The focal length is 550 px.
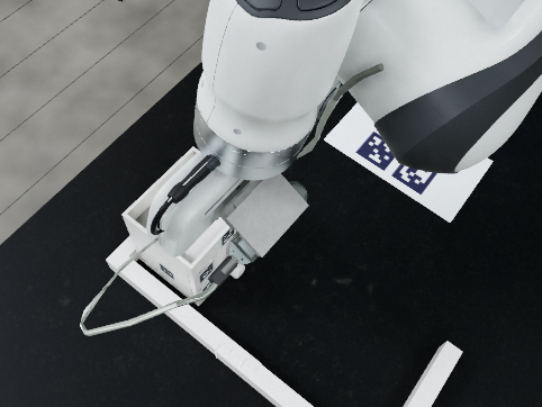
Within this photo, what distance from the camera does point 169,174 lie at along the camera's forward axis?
0.60 meters

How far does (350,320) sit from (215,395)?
0.583 ft

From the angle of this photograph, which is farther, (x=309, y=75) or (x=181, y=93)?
(x=181, y=93)

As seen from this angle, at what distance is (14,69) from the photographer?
1744mm

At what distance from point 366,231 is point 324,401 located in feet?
0.72

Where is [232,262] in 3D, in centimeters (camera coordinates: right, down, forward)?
(-3.1, 4.7, 43.5)

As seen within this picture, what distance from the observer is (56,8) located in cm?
188.2

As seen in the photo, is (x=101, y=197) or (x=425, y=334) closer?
(x=425, y=334)

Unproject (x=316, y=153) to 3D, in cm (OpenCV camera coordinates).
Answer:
(6.4, -7.0, 76.8)

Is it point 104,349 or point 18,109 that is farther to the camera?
point 18,109

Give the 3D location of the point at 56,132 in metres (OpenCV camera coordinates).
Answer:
(-0.643, -0.214, 1.639)

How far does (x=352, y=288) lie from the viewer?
0.68 meters

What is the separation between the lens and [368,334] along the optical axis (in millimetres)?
650

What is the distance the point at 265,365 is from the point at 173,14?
156.4cm

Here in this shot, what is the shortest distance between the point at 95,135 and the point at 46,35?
18.05 inches

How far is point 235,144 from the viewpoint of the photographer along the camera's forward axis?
14.80 inches

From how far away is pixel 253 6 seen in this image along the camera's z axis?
10.95 inches

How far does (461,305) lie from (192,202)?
413 mm

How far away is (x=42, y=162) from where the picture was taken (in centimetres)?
158.6

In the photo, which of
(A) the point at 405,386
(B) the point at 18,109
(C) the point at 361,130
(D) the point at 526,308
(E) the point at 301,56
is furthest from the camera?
(B) the point at 18,109

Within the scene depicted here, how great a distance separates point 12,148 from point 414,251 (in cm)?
131.9

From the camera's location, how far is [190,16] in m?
1.90

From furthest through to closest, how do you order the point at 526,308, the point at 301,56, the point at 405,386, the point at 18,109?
1. the point at 18,109
2. the point at 526,308
3. the point at 405,386
4. the point at 301,56
